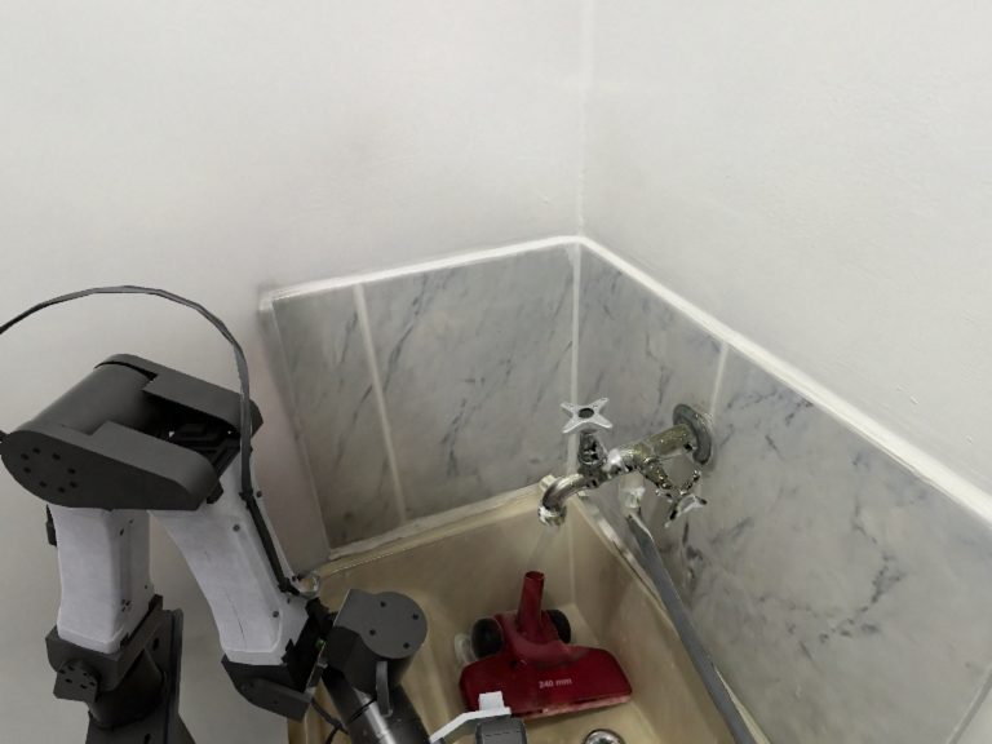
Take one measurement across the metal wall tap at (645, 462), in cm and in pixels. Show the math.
Actual size: about 14.9 cm
Edges: (545, 492), (712, 444)
Size in pixels = sqrt((712 - 545)^2 + (492 - 444)^2) = 174 px
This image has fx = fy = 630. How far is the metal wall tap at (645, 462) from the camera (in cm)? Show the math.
Depth = focal length * actual size / size in pixels = 630 * 14.9 / 174 = 53.9 cm
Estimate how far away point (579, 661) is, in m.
0.82
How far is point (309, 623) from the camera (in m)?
0.55
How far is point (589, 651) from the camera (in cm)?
84.2
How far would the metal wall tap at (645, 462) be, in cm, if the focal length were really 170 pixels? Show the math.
Depth = focal length * actual size / size in pixels = 170 * 14.9 / 174 = 14.6 cm
